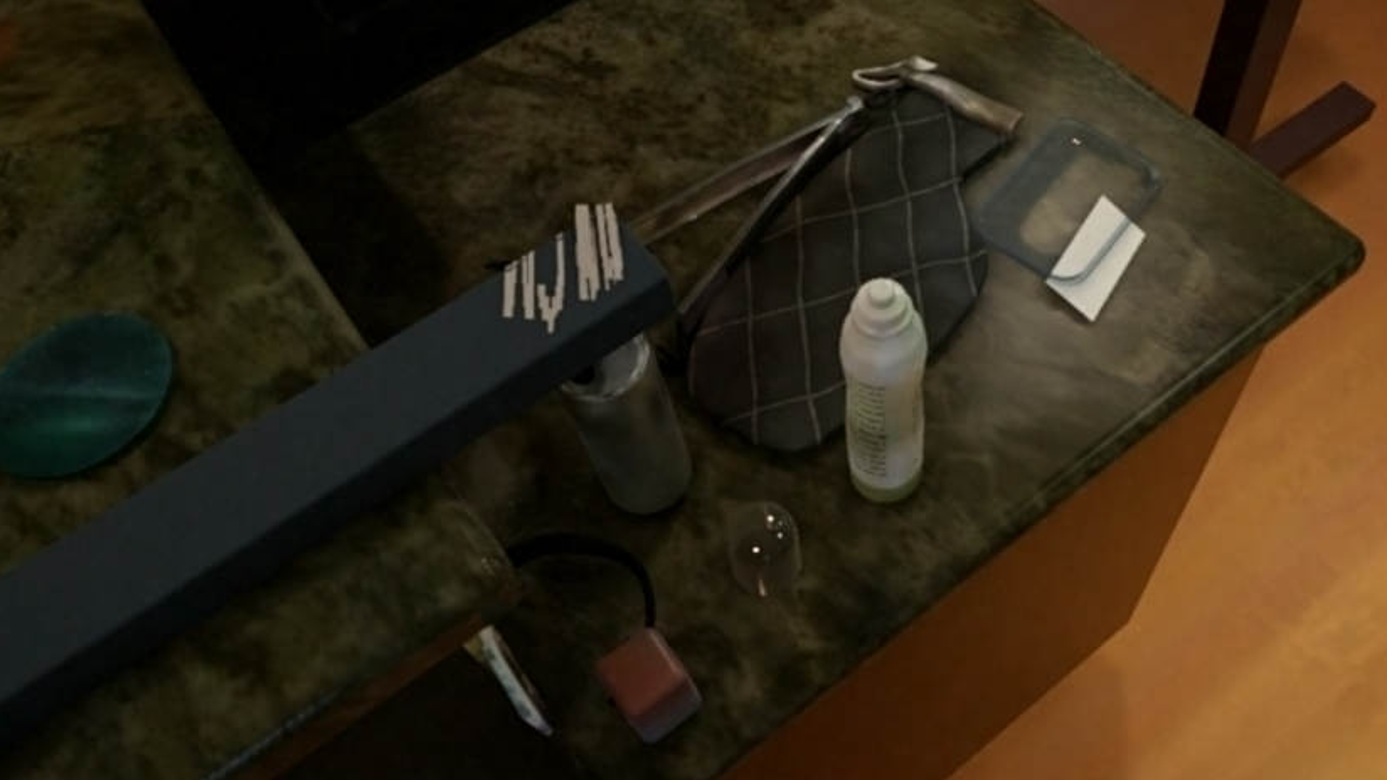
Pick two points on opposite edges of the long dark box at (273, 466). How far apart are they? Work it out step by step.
Physical span ≈ 6.6 cm
Endpoints: (247, 425), (321, 540)
Span in the image = √((321 − 247)² + (540 − 425)²) = 137 px
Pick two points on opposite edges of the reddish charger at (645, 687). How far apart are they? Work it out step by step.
Physical span ≈ 3.9 cm
Endpoints: (619, 707), (680, 663)
Span in the image = √((680 − 619)² + (707 − 663)²) = 75 px
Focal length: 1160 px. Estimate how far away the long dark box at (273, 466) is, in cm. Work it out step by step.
Distance = focal length × physical span / span in the image = 1160 × 6.6 / 137 = 55.9 cm
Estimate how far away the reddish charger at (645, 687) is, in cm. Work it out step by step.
Distance = focal length × physical span / span in the image = 1160 × 3.9 / 75 = 60.3 cm
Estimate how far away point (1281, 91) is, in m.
2.122
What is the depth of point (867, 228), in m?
0.849
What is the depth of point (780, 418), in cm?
77.1
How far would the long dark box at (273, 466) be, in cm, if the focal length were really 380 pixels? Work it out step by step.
Distance = focal length × physical span / span in the image = 380 × 6.6 / 137 = 18.3 cm
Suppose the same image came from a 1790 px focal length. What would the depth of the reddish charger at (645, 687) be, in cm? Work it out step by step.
Distance = focal length × physical span / span in the image = 1790 × 3.9 / 75 = 93.1 cm
